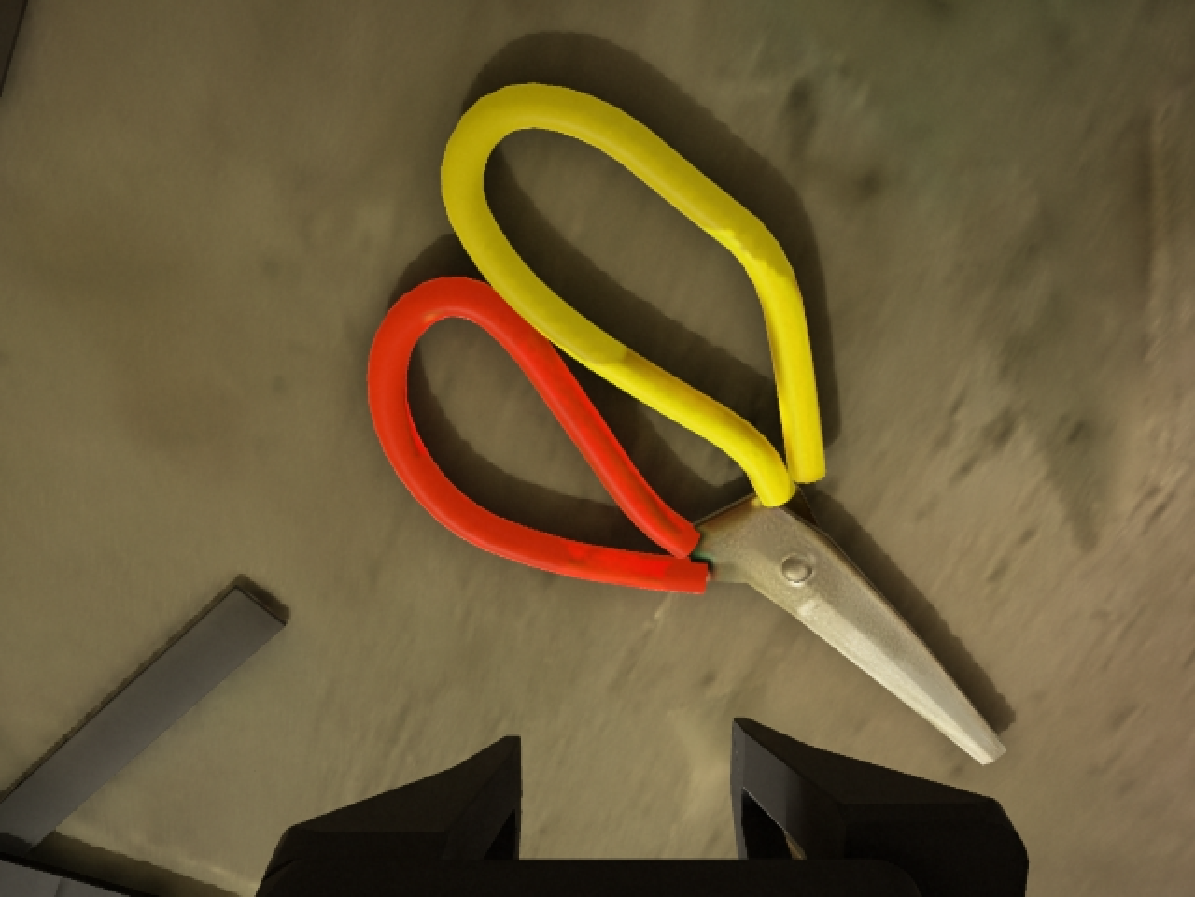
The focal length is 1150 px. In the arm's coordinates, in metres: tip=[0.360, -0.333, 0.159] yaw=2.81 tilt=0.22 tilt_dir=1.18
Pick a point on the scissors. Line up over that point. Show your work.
Scissors: pixel (768, 550)
Where the gripper would land: (623, 510)
Gap right in the image: about 0.037 m
Gap up in the image: about -0.012 m
Image right, in the arm's axes = (cos(yaw), sin(yaw)) = (cos(2.81), sin(2.81)) = (-0.946, 0.326)
Image up, in the arm's axes = (-sin(yaw), cos(yaw)) = (-0.326, -0.946)
Move = gap right * image right + gap up * image up = 0.037 * (-0.946, 0.326) + (-0.012) * (-0.326, -0.946) = (-0.031, 0.023) m
New position = tip + move = (0.360, -0.333) + (-0.031, 0.023) = (0.329, -0.310) m
Distance to move = sqrt((-0.031)^2 + 0.023^2) = 0.039 m
Lined up already (within 0.02 m)? 0.039 >= 0.02, so no
